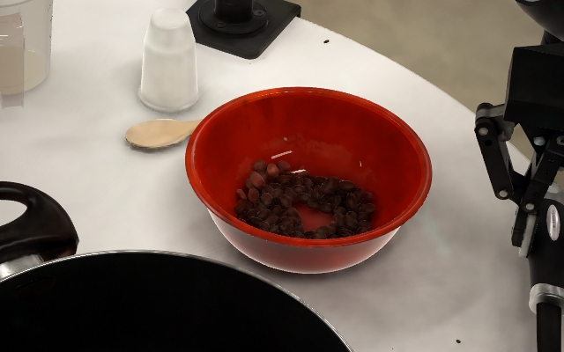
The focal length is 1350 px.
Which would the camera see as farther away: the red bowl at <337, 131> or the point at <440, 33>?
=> The point at <440, 33>, by depth.
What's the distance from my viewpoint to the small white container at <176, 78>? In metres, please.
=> Depth: 0.99 m.
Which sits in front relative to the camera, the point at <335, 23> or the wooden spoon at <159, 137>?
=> The wooden spoon at <159, 137> is closer.
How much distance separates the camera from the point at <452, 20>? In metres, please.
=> I'd estimate 2.42 m.
